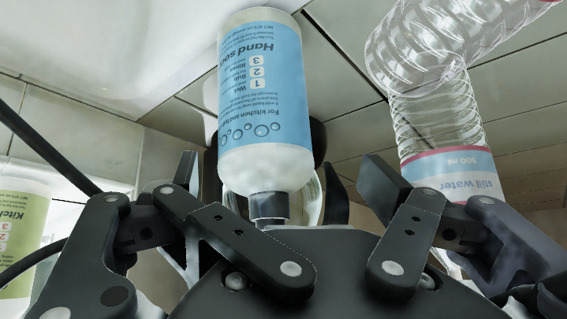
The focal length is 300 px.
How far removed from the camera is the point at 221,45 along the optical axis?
0.219m

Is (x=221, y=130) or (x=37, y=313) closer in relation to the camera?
(x=37, y=313)

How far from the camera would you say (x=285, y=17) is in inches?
8.62

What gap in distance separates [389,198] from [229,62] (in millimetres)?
137

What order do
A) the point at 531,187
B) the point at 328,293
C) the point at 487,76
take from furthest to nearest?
the point at 531,187
the point at 487,76
the point at 328,293

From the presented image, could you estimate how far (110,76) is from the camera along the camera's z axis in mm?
297

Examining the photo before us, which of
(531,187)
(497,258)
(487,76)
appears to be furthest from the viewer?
(531,187)

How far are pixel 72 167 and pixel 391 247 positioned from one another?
0.358 ft

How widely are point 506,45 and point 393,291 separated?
294 mm

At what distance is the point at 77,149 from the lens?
0.295 metres

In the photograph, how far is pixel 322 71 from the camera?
298 millimetres

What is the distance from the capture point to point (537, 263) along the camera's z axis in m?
0.098

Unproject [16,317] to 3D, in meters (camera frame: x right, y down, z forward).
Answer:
(-0.251, 0.148, 0.243)

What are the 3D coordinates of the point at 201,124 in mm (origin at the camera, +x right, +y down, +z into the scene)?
(-108, -45, 377)

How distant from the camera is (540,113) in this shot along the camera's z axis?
41.4 centimetres

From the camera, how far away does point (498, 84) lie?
1.134 feet

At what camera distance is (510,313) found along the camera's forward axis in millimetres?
85

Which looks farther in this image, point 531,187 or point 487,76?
point 531,187

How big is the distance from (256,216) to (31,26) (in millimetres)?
268

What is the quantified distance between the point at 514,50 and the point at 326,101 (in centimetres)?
16.1

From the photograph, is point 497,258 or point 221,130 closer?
point 497,258

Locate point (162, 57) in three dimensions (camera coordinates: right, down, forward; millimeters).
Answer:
(-115, -95, 271)

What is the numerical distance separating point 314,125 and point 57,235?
0.441m
